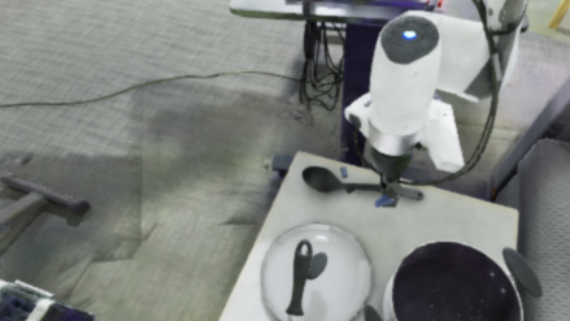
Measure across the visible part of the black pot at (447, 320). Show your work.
Actual size ≈ 23.7 cm
Opposite edges: (383, 300), (523, 316)
Size in pixels = √((523 − 383)² + (316 − 300)²) = 141 px
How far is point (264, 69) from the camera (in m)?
1.691
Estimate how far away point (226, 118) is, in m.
1.530
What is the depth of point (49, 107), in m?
1.568
